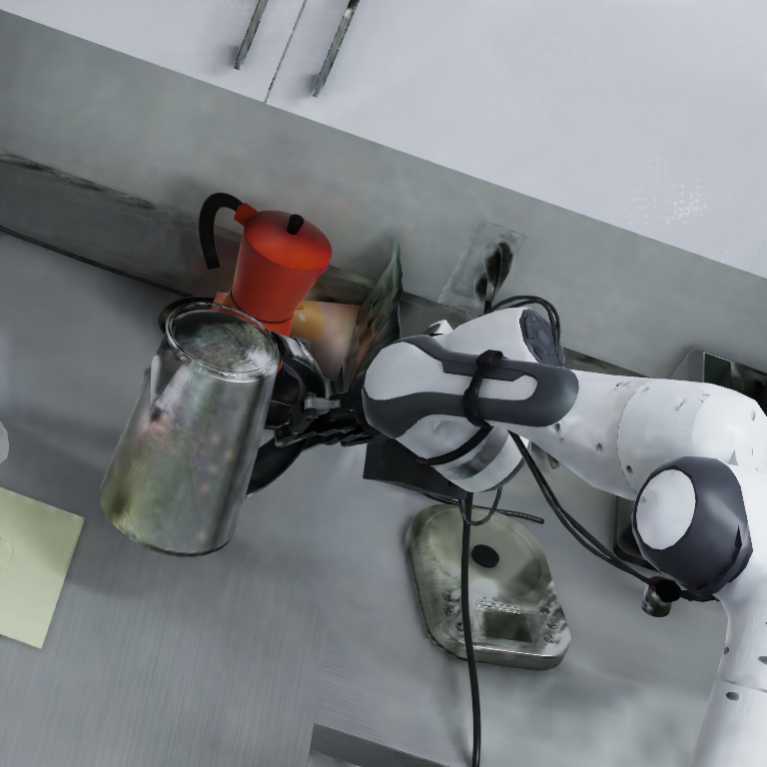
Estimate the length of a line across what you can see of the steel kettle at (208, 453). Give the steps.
Actual span ≈ 25.2 cm
Edge pixels: (168, 555), (260, 323)
Apparent span = √((260 - 168)² + (555 - 323)²) = 250 px
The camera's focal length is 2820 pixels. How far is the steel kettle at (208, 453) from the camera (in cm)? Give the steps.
Depth = focal length · actual span / apparent span = 2820 · 25.2 / 250 = 284.3 cm
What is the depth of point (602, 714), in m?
3.065
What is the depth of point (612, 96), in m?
2.788
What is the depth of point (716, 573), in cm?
230.7
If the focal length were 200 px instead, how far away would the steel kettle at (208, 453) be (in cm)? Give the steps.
Depth = focal length · actual span / apparent span = 200 · 25.2 / 250 = 20.2 cm
